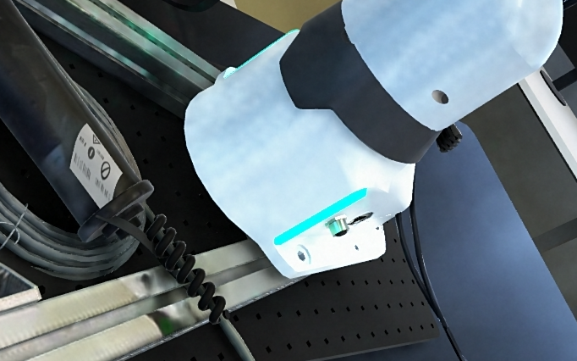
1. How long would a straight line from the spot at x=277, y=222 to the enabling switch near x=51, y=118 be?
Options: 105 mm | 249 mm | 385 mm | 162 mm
162 mm
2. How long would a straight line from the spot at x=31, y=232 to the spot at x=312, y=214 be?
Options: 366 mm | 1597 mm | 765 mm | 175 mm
175 mm
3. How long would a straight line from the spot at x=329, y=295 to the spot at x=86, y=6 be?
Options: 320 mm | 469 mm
320 mm
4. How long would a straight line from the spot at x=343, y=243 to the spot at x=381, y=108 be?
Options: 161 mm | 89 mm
161 mm
